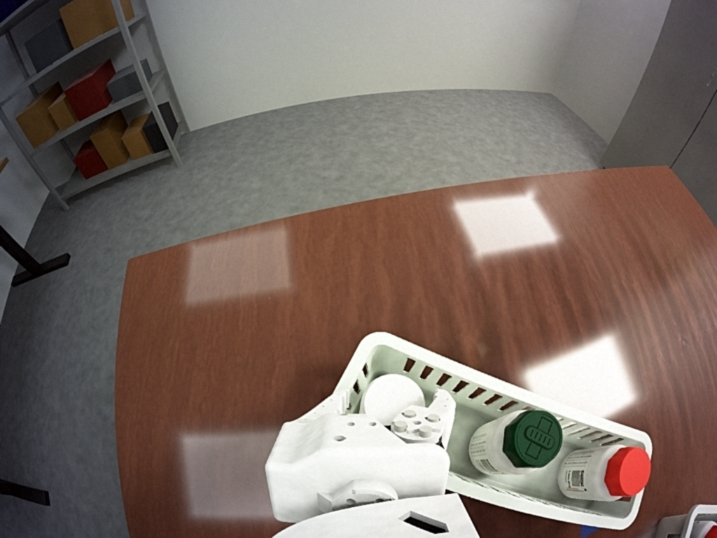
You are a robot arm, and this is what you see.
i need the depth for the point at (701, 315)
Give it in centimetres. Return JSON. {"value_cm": 26}
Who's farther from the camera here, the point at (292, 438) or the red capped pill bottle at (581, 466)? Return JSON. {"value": "red capped pill bottle at (581, 466)"}
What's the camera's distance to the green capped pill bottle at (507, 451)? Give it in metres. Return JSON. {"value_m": 0.15}
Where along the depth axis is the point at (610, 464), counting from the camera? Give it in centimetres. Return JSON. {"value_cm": 14}
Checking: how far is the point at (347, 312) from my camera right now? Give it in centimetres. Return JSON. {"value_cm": 29}
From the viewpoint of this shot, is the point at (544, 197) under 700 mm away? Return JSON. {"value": true}
